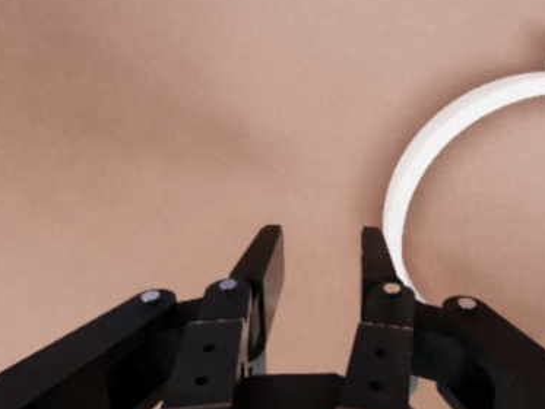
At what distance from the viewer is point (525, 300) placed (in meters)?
0.249

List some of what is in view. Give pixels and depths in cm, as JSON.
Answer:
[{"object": "white curved bracket", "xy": [411, 164], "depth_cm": 20.8}]

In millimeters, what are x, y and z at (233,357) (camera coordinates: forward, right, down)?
(97, -7, 30)

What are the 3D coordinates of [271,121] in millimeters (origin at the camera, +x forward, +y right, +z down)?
(242, 1, -44)

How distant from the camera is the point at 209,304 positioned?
0.124m

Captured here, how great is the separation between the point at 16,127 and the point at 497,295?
278 millimetres

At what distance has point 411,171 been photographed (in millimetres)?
209

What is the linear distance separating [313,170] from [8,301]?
0.198 m

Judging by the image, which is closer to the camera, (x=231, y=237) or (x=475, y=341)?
(x=475, y=341)

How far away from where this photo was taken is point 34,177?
0.906ft

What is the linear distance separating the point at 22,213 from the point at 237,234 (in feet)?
0.395

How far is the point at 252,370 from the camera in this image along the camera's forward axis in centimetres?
12.9

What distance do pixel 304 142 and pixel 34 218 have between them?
15.8 centimetres

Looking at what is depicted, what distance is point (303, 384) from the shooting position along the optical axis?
96mm

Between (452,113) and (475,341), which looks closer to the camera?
(475,341)

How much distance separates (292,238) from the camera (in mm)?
262

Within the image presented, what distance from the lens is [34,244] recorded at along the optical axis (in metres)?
0.290

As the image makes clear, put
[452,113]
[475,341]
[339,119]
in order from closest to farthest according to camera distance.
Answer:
[475,341]
[452,113]
[339,119]
